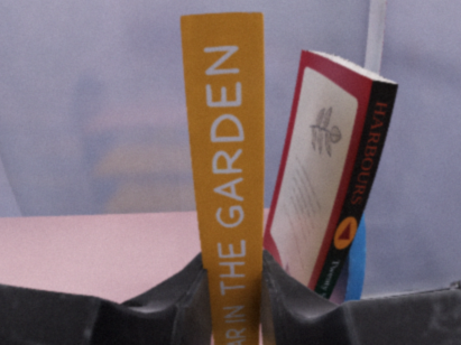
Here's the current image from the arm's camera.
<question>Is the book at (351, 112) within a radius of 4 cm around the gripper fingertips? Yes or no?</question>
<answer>No</answer>
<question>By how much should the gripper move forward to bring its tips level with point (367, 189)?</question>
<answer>To be level with point (367, 189), the gripper must still advance 2.3 cm.</answer>
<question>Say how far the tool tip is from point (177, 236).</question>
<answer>Measured from the fingertips, point (177, 236) is 21.8 cm away.</answer>
